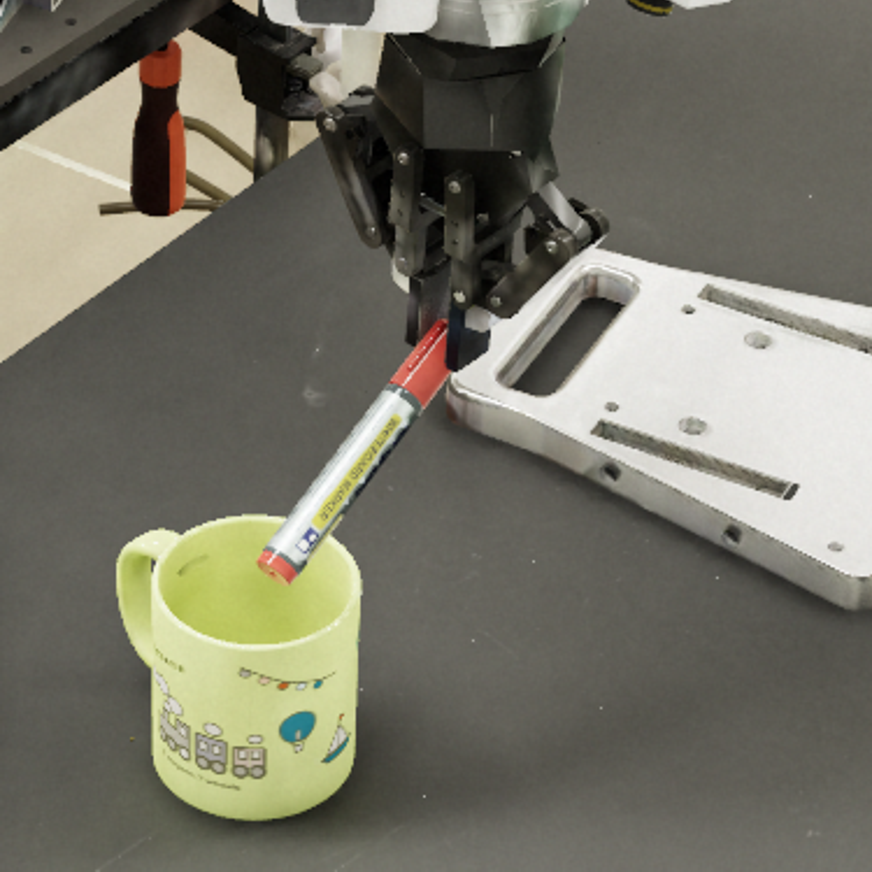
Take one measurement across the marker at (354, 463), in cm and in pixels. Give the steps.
True span ≈ 9.5 cm
Edges: (270, 577), (409, 391)
Span in pixels = √((409 - 270)² + (577 - 391)²) = 232 px
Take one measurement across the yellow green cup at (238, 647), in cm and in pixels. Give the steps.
True span ≈ 12.5 cm
Edges: (238, 516), (238, 818)
Span in pixels = 818 - 516 = 302 px
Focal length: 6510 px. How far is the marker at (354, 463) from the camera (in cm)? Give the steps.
Distance = focal length · true span / span in pixels = 6510 · 9.5 / 232 = 266.6 cm
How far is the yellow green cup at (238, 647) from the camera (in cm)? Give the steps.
Distance = focal length · true span / span in pixels = 6510 · 12.5 / 302 = 269.5 cm
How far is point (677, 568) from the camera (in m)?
2.841
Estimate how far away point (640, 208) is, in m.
3.044
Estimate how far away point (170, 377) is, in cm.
291.9
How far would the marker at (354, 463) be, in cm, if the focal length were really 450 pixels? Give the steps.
Distance = focal length · true span / span in pixels = 450 · 9.5 / 232 = 18.4 cm
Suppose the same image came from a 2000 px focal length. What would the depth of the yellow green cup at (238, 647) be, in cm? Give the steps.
Distance = focal length · true span / span in pixels = 2000 · 12.5 / 302 = 82.8 cm
